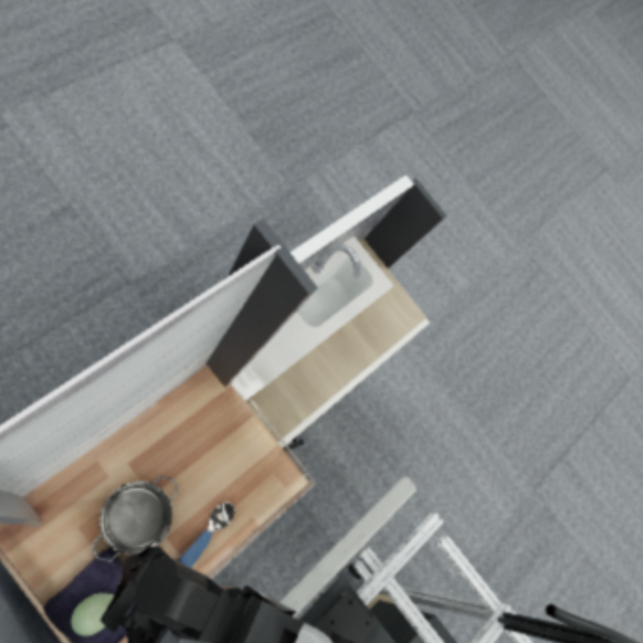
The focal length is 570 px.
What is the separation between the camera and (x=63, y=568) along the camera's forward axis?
74.7 centimetres

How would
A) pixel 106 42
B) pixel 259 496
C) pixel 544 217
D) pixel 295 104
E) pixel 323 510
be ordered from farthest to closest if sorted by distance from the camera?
pixel 544 217
pixel 295 104
pixel 106 42
pixel 323 510
pixel 259 496

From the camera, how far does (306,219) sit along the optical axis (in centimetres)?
179.3

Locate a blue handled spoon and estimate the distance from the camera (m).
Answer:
[221,519], 0.841 m

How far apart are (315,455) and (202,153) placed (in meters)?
0.958

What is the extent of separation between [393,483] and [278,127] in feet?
3.820

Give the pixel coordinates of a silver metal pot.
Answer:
(136, 510)

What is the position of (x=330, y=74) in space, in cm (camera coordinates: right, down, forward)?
(2.8, -84.5, 202.1)

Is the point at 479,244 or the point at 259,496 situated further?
the point at 479,244

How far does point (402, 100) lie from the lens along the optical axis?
2.098m

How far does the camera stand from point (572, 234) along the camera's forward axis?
217.7 centimetres

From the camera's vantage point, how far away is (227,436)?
88.7 centimetres

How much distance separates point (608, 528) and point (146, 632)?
5.425ft

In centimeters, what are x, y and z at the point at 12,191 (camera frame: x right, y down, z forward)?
(-82.6, -34.6, 149.6)

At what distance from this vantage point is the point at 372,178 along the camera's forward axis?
193.7cm

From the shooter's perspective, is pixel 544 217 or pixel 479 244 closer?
pixel 479 244

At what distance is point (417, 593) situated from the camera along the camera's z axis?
4.049 feet

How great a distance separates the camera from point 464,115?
2.182 m

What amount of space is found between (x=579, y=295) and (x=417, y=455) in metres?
0.901
